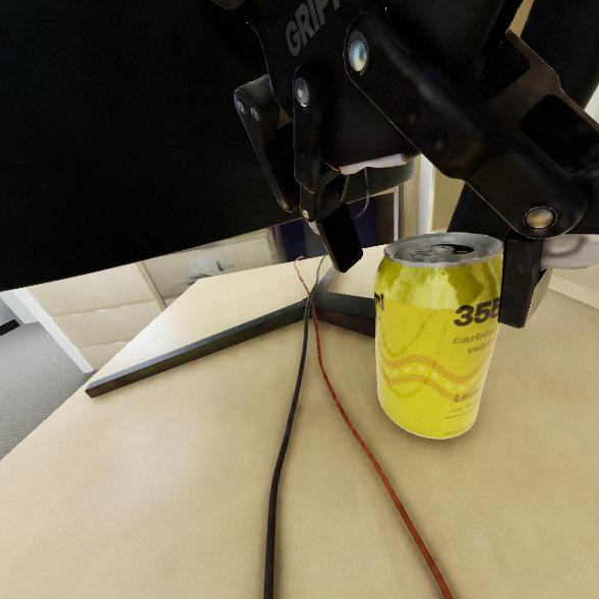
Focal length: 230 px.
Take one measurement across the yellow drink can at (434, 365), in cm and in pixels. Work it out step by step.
Actual size ≈ 12.6 cm
Edges: (432, 438), (439, 232)
Size in pixels = √((439 - 432)² + (438 - 232)²) = 206 px
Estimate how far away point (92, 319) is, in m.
1.465
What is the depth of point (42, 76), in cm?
16.6
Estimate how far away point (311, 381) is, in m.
0.218
